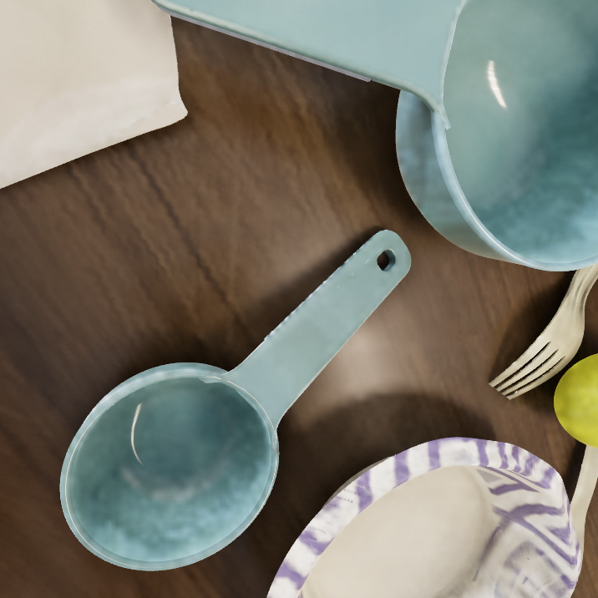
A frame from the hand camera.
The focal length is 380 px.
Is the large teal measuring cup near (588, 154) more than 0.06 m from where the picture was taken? yes
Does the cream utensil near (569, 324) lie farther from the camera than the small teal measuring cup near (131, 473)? yes
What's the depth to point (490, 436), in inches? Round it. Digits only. 7
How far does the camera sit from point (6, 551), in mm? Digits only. 147
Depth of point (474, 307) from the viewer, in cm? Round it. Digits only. 17
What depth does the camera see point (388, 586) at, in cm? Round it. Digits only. 19
